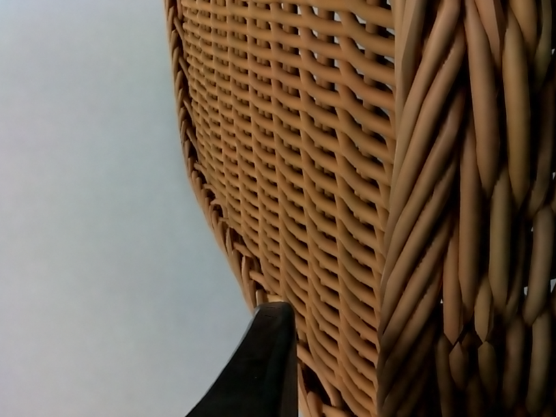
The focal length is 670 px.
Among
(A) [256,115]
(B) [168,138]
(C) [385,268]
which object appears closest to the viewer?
(C) [385,268]

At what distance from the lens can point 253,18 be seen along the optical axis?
0.211 m

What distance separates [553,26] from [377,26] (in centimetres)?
3.9

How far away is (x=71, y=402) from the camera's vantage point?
0.368 meters

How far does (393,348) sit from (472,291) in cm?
2.0

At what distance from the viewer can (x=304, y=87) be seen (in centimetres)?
17.4

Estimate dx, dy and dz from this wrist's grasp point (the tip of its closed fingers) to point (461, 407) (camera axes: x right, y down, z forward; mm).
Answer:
(-15, 18, 14)

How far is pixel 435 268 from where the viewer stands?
0.117 metres

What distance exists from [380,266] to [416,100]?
0.051m

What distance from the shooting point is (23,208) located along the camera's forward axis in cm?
39.4

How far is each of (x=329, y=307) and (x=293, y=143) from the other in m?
0.047

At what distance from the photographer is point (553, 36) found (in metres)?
0.101

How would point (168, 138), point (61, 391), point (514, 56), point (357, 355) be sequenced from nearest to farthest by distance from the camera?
point (514, 56) < point (357, 355) < point (61, 391) < point (168, 138)

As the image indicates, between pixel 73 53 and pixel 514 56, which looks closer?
pixel 514 56

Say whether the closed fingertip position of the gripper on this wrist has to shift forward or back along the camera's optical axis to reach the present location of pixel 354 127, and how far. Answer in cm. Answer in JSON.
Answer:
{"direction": "forward", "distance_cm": 2.3}

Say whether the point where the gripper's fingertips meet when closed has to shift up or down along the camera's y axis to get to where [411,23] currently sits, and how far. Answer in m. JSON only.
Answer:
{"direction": "up", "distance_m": 0.049}

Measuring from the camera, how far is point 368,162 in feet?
0.468

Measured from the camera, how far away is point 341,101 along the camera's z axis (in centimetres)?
15.3

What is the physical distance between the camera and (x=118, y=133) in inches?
16.05

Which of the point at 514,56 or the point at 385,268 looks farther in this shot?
the point at 385,268

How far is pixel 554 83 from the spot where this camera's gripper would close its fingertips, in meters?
0.046

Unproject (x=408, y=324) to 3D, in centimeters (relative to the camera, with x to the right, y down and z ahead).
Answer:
(2.4, 2.1, 12.3)

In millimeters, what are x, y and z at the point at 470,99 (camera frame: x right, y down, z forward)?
(30, -17, 104)

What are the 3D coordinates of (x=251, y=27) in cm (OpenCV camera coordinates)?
(-0.8, -5.4, 20.3)

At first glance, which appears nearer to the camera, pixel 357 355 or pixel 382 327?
pixel 382 327

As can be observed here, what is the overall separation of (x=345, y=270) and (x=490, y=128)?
7.3 centimetres

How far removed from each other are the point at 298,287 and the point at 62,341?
0.214 m
